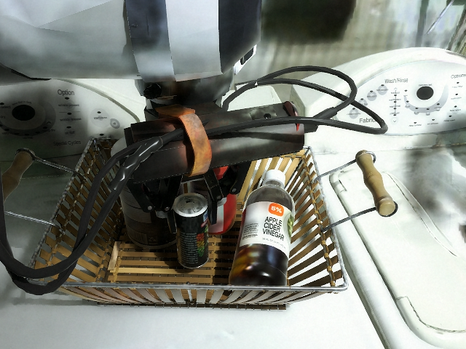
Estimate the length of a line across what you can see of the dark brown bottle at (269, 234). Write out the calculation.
Real size ~ 6.5 cm
Edges: (239, 231), (291, 237)
Size in the image = sqrt((291 - 239)**2 + (237 - 231)**2) = 52 px
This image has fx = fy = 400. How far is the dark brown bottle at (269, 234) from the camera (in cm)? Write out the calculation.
Distance from the camera = focal length * real size / size in the image = 400 * 6.5 / 52 = 50.0 cm
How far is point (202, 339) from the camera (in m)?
0.46
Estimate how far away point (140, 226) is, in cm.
52.4
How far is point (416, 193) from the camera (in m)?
0.67
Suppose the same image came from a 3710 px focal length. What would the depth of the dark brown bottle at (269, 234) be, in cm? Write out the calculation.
Distance from the camera = focal length * real size / size in the image = 3710 * 6.5 / 52 = 463.8 cm
